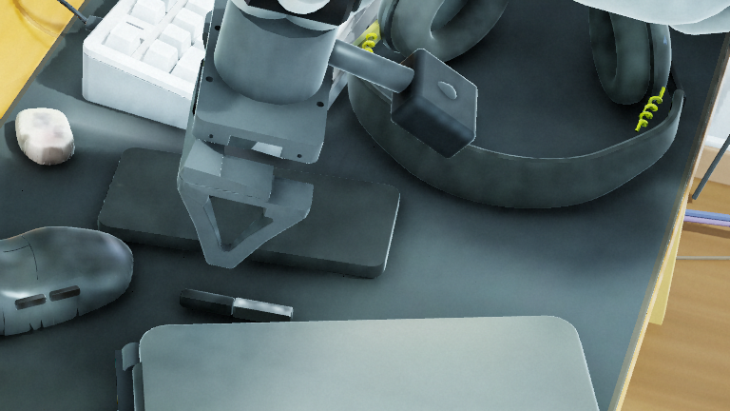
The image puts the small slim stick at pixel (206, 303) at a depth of 1.3 metres.
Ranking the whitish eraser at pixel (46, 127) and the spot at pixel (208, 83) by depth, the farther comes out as the whitish eraser at pixel (46, 127).
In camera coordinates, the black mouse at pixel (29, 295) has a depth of 1.3 metres.
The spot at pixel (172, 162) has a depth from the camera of 1.4 metres.
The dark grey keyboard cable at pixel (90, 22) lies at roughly 1.5 metres from the camera.
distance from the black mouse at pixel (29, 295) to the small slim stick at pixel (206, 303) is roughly 0.1 metres
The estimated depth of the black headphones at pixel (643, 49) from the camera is 1.5 metres.
